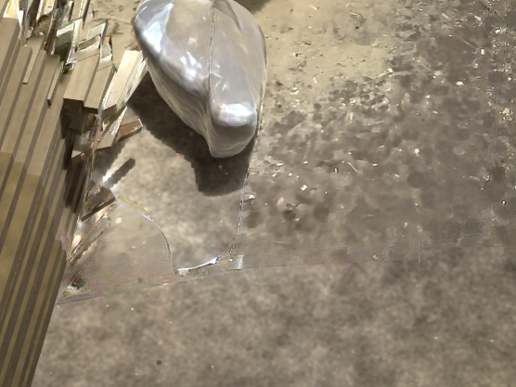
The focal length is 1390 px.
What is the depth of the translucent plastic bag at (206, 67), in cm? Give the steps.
Real size ≈ 20.9 cm
Edges: (156, 89), (266, 42)
Apparent size = √((266 − 156)² + (89 − 42)²) = 120 px
Depth = focal length × real size / apparent size = 1390 × 20.9 / 120 = 242.1 cm
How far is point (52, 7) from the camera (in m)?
2.233
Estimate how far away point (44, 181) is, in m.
2.144
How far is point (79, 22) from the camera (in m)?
2.292
